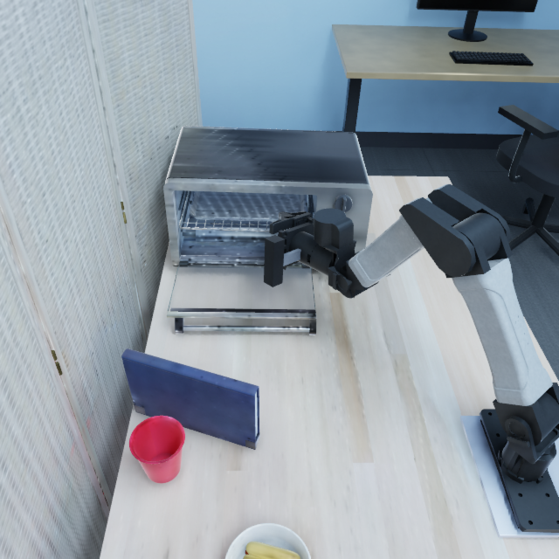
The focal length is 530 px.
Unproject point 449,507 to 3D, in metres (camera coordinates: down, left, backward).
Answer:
(0.335, -0.250, -0.778)

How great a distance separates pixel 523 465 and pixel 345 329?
400 mm

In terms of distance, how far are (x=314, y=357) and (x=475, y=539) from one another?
39.2cm

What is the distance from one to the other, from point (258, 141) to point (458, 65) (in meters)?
1.648

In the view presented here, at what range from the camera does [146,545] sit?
0.726 meters

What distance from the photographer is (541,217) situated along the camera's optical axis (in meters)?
2.469

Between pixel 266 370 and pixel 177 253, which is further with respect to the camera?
pixel 177 253

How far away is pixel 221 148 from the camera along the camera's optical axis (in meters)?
1.153

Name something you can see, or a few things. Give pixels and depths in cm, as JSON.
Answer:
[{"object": "dark blue book", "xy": [215, 409], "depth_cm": 80.4}, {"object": "red cup", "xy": [161, 466], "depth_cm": 74.8}]

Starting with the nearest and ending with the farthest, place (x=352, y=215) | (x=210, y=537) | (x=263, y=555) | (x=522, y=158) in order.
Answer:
(x=263, y=555) → (x=210, y=537) → (x=352, y=215) → (x=522, y=158)

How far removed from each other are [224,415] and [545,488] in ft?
1.597

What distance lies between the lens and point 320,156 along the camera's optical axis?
1.147 metres

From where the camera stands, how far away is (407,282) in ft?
3.823

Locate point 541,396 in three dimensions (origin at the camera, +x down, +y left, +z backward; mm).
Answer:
(163, -366, -738)

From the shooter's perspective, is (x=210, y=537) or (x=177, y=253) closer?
(x=210, y=537)

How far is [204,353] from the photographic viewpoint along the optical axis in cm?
99.3

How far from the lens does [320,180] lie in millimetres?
1069

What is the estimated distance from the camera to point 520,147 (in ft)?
6.966
